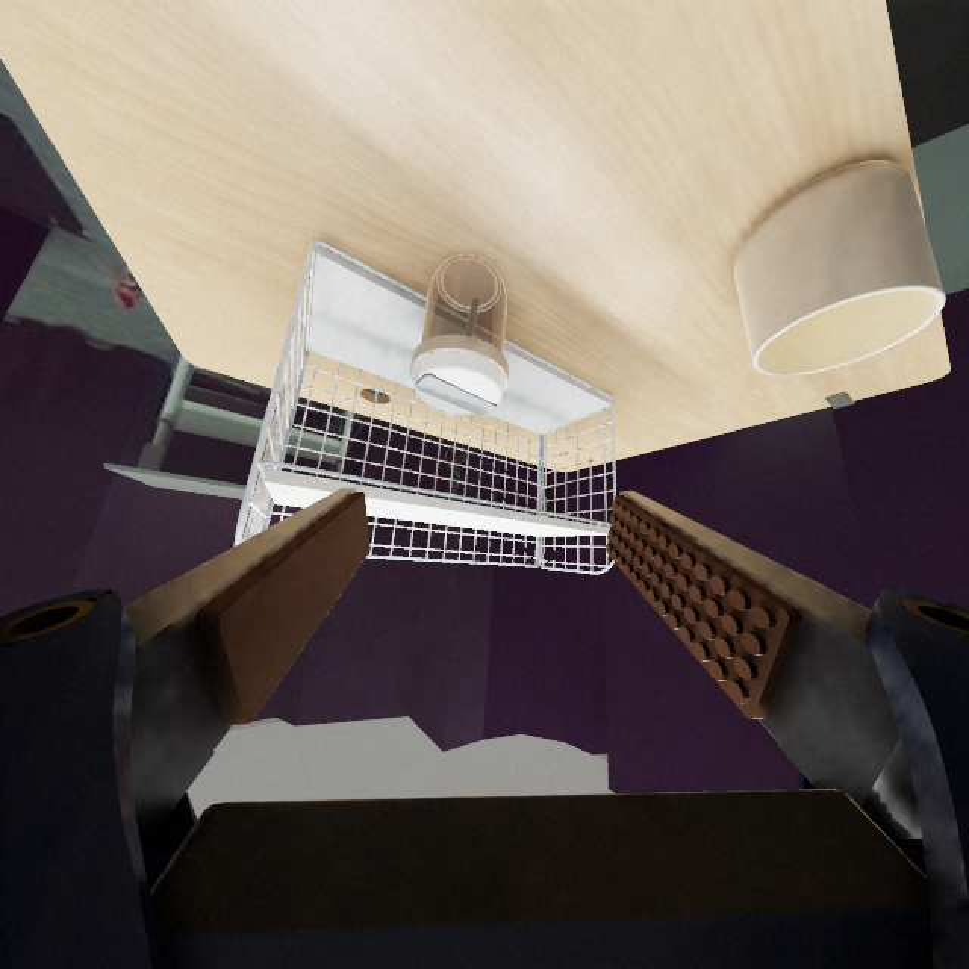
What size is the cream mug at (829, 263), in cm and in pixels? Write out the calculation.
Real size ~ 11.7 cm
Edge pixels: (807, 183), (857, 360)
Size in the image = sqrt((857 - 807)**2 + (360 - 183)**2) = 184 px
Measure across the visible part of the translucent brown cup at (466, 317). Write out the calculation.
Real size ~ 6.5 cm
Edge pixels: (425, 314), (505, 321)
Size in the image = sqrt((505 - 425)**2 + (321 - 314)**2) = 80 px
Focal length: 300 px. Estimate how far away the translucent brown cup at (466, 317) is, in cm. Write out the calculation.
Depth = focal length * real size / size in the image = 300 * 6.5 / 80 = 24.4 cm
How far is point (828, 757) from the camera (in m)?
0.04
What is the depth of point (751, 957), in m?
0.01
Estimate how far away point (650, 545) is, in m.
0.07
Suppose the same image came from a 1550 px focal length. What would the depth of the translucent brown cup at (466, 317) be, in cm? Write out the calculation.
Depth = focal length * real size / size in the image = 1550 * 6.5 / 80 = 125.9 cm
